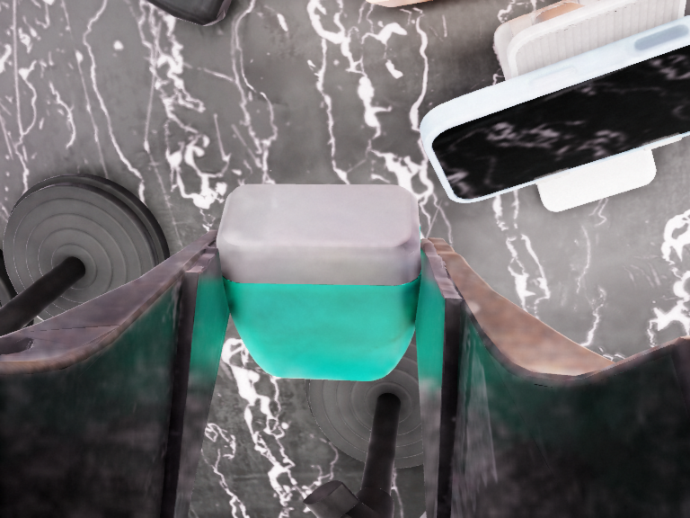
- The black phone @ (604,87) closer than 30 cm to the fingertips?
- yes
